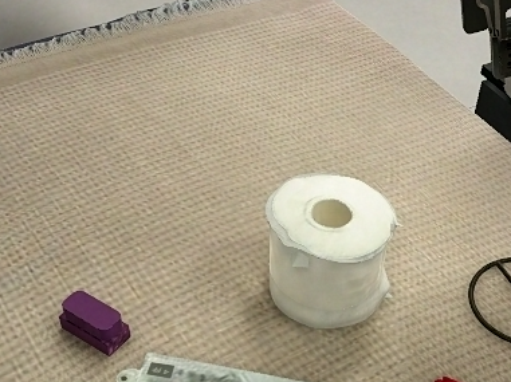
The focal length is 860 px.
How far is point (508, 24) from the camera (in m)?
0.623
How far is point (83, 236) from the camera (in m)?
0.953
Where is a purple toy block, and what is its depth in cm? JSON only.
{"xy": [83, 319], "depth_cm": 82.7}
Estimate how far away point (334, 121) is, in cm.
111.2
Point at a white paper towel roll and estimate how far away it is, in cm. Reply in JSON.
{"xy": [306, 211], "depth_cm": 84.7}
